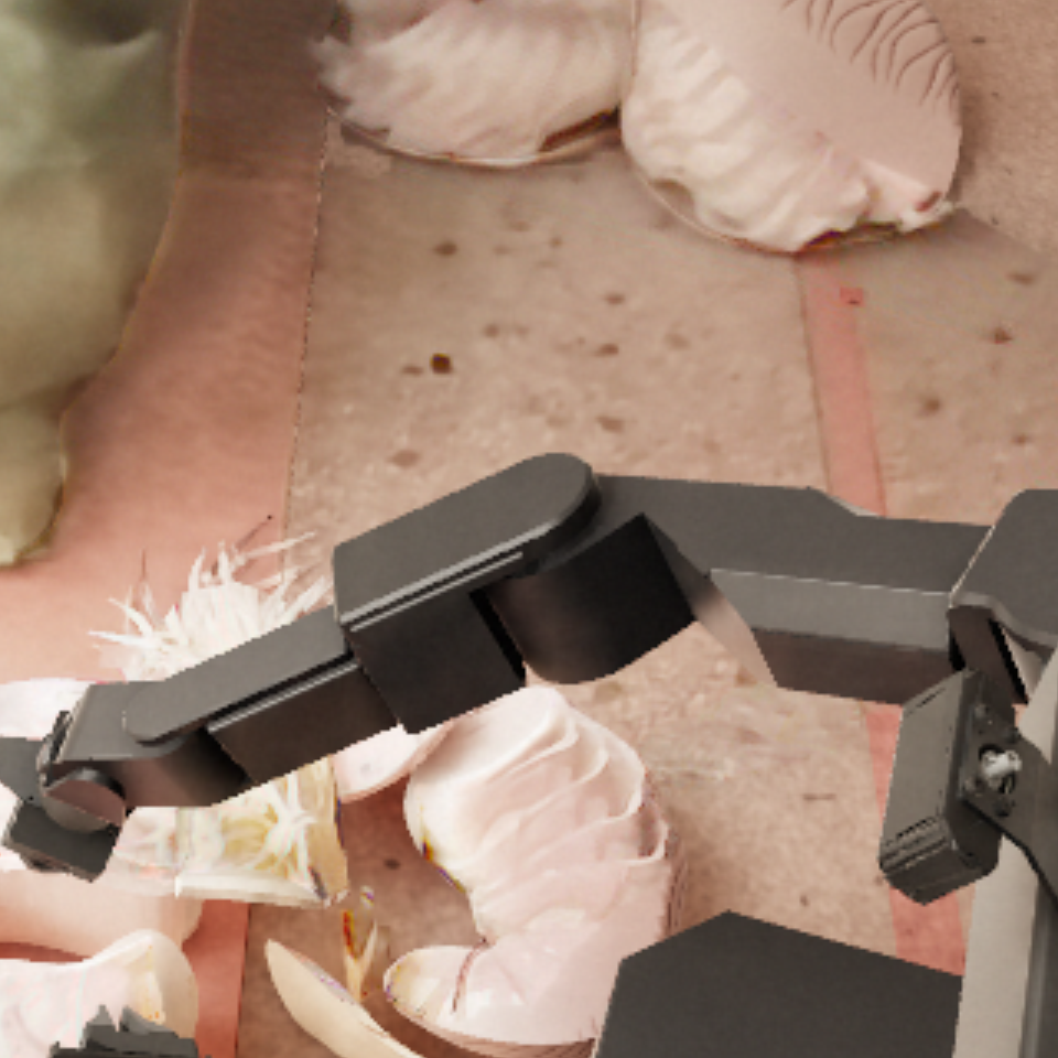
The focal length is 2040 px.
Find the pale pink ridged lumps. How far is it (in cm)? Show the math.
Location: (805, 104)
Edges: (632, 32), (961, 87)
Apparent span = sqrt((961 - 632)**2 + (87 - 32)**2) = 334 px
Physical span ~ 39.9 cm
Depth = focal length * physical span / apparent span = 2040 * 39.9 / 334 = 243.7 cm
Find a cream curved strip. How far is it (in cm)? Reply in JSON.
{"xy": [289, 973], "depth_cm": 152.9}
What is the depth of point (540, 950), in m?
1.474
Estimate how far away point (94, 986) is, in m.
1.385
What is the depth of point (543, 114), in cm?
224.2
